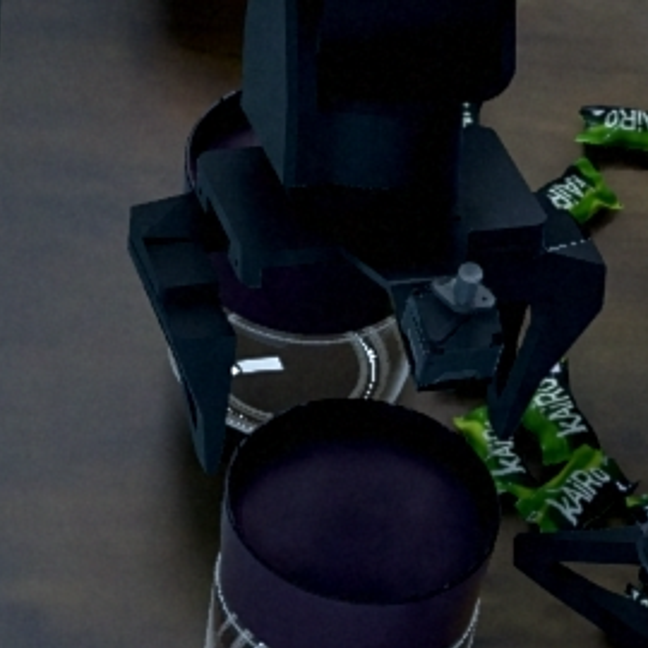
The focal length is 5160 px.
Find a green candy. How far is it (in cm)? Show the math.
Position in the image: (586, 495)
Opposite edges: (559, 474), (597, 518)
Size in pixels = sqrt((597 - 559)^2 + (518 - 474)^2) = 58 px
True size ≈ 2.1 cm
Depth = focal length * true size / size in pixels = 5160 * 2.1 / 58 = 186.8 cm
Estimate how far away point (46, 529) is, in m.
1.837
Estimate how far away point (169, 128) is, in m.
1.976
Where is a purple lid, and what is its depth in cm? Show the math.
Position in the image: (361, 553)
Opposite edges: (220, 537), (496, 537)
Size in pixels = 496 - 220 = 276 px
True size ≈ 9.2 cm
Depth = focal length * true size / size in pixels = 5160 * 9.2 / 276 = 172.0 cm
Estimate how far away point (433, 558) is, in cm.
173.0
